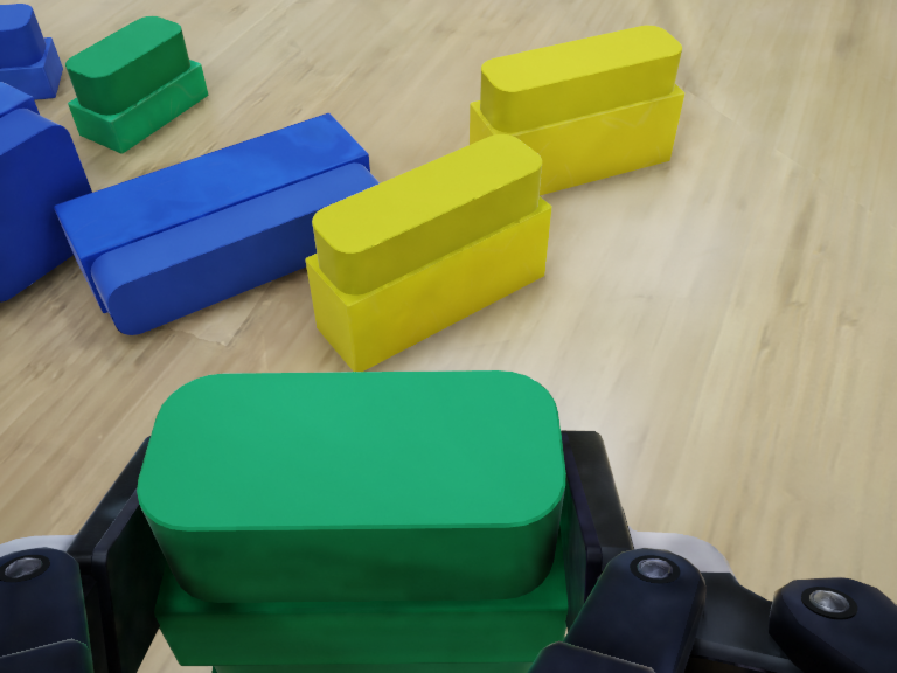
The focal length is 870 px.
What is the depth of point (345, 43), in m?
0.504
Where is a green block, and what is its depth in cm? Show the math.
Position in the image: (335, 501)
Edge pixels: (147, 520), (560, 516)
Span in pixels = √((560 − 147)² + (520 − 516)²) = 413 px
True span ≈ 5.5 cm
Distance = focal length × true span / span in pixels = 870 × 5.5 / 413 = 11.6 cm
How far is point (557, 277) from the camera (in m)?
0.371
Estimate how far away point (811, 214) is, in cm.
39.9
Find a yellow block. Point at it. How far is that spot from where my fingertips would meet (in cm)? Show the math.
Where the fingertips would meet: pixel (373, 478), depth ≈ 15.4 cm
Yellow block: pixel (593, 88), depth ≈ 37.7 cm
Ahead = object depth − fingertip depth = 37.7 − 15.4 = 22.3 cm
Right of the fingertips ≈ 7.6 cm
Down from the fingertips ≈ -13.3 cm
Straight-line distance = √(ahead² + right² + down²) = √(22.3² + 7.6² + (-13.3)²) = 27.1 cm
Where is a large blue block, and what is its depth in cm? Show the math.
Position in the image: (264, 195)
Edge pixels: (83, 274), (373, 175)
Span in pixels = √((373 − 83)² + (274 − 175)²) = 306 px
True span ≈ 12.3 cm
Distance = focal length × true span / span in pixels = 870 × 12.3 / 306 = 35.0 cm
